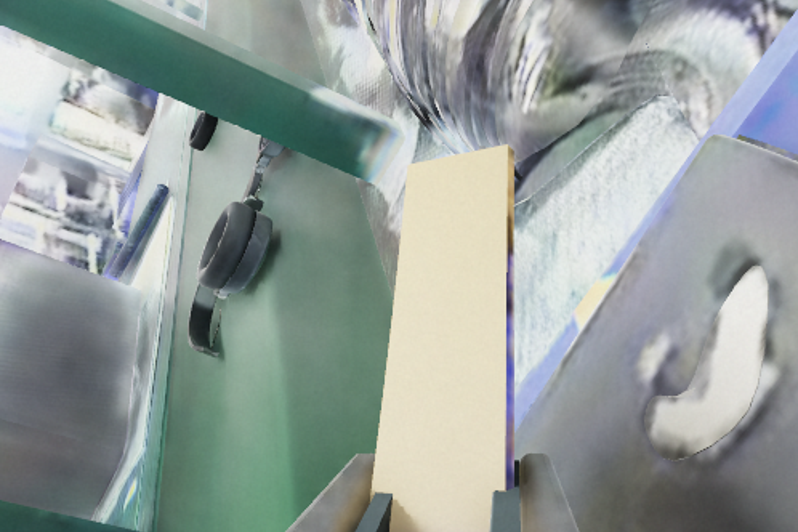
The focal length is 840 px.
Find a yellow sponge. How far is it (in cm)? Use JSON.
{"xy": [449, 215], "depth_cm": 11.8}
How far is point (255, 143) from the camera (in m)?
1.196
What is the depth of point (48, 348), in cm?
117.0
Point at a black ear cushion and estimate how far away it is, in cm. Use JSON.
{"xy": [205, 125], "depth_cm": 154.7}
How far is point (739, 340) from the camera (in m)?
0.147
